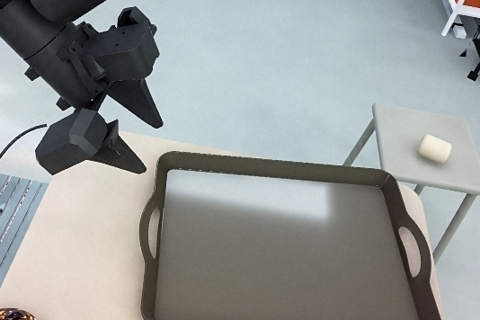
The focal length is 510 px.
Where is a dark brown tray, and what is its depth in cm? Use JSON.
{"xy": [218, 207], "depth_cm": 78.1}
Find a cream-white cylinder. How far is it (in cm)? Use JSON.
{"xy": [432, 153], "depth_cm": 150.3}
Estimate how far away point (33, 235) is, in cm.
71.1
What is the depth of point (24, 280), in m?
0.663
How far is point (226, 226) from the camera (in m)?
0.757
